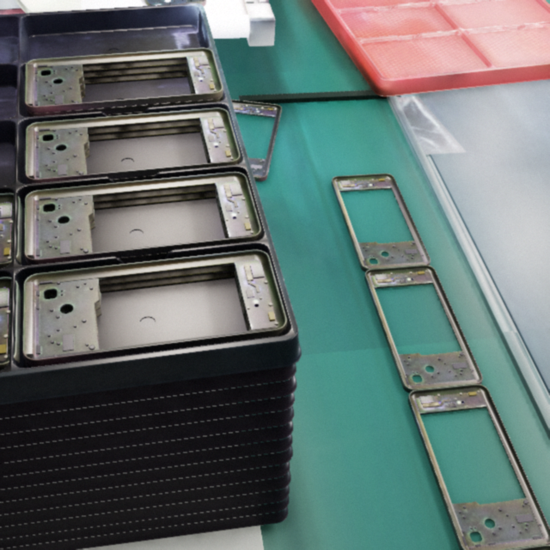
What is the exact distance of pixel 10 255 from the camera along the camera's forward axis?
61.2 cm

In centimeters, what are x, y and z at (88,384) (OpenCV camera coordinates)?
(-11.9, 7.0, 54.5)

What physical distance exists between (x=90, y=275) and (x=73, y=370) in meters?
0.088

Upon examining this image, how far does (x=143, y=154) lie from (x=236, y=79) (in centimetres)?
53.8

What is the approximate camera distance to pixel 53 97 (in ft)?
2.458

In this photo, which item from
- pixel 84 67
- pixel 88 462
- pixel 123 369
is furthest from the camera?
pixel 84 67

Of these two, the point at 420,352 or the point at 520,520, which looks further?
the point at 420,352

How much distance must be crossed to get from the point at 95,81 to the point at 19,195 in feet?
0.638

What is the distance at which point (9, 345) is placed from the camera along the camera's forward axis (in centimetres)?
55.2

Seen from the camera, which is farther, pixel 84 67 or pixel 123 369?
pixel 84 67

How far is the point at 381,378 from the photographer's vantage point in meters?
0.835

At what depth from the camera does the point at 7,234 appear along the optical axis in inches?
24.73

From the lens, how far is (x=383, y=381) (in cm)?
83.2

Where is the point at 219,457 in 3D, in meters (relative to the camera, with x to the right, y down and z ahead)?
(-0.041, 0.134, 0.627)

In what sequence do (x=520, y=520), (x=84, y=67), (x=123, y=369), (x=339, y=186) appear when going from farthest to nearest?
1. (x=339, y=186)
2. (x=84, y=67)
3. (x=520, y=520)
4. (x=123, y=369)

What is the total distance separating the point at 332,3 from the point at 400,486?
0.883 metres

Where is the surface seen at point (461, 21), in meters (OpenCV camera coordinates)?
(0.294, -0.399, 1.347)

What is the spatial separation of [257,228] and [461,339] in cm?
32.6

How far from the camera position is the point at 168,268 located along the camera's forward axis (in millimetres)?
608

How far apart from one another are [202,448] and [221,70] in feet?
1.186

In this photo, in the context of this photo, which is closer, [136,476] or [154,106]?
[136,476]

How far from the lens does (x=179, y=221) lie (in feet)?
2.197

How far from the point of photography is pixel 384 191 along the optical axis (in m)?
1.058
